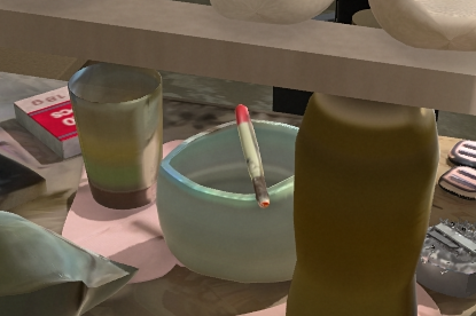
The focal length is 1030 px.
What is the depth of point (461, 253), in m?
0.77
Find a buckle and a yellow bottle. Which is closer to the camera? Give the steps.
Buckle: at (455, 183), depth ≈ 89.3 cm
Yellow bottle: at (371, 204), depth ≈ 56.9 cm
Compare the depths: 56.9 < 89.3
Closer to the camera: yellow bottle
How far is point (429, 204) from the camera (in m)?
0.60
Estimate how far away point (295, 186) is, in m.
0.60
